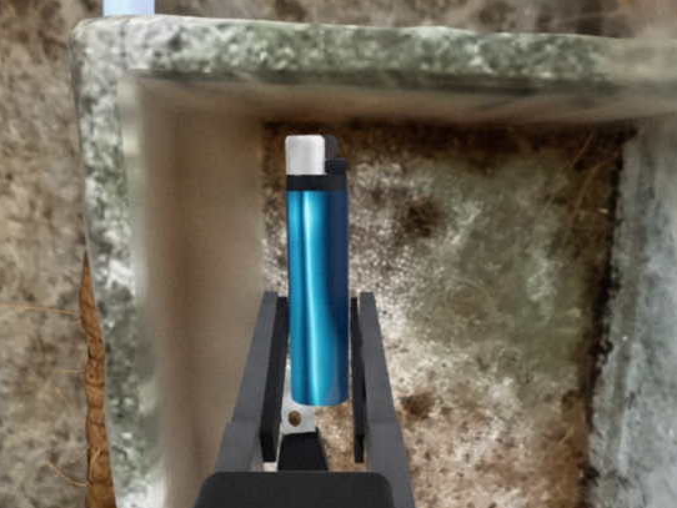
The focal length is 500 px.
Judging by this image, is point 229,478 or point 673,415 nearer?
point 229,478

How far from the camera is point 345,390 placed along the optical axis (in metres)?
0.149

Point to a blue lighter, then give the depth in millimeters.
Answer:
[319, 175], 134 millimeters

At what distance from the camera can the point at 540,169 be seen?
20.1 centimetres

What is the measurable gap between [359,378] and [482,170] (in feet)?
0.376

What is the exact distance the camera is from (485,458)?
0.231 metres

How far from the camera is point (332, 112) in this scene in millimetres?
187

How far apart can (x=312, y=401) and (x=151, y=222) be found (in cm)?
7.8

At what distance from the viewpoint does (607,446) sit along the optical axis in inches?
8.76

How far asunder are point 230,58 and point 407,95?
0.181 feet

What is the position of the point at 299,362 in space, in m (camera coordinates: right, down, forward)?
(-0.012, 0.032, 0.146)

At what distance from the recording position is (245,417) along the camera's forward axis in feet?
0.372

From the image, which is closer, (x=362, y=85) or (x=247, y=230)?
(x=362, y=85)

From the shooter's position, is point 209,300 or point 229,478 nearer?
point 229,478

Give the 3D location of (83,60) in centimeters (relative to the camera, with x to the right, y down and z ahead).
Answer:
(-7.2, -5.5, 13.8)

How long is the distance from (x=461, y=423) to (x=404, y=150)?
0.409ft

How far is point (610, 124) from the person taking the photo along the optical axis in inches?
7.80

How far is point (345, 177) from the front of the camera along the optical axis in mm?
137
